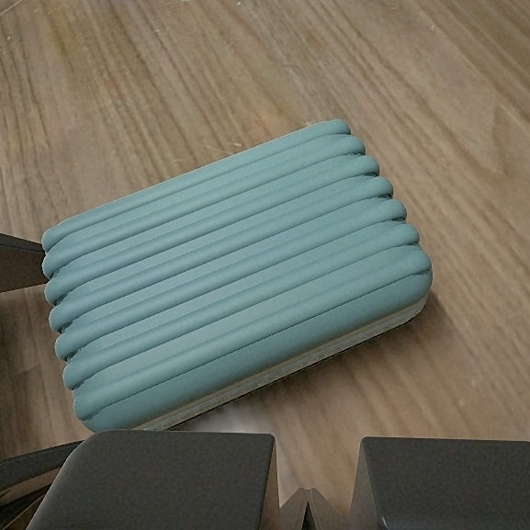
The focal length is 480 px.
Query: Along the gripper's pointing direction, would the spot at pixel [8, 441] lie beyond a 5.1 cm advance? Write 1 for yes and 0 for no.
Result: 0
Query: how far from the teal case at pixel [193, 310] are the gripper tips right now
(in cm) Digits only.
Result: 6.8
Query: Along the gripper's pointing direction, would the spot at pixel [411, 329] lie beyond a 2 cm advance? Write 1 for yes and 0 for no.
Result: 1
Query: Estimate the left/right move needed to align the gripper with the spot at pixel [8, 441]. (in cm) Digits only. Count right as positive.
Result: -10.7
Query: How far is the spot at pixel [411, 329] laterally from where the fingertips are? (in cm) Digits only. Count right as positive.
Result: 3.9
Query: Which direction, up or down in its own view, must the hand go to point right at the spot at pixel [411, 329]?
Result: up
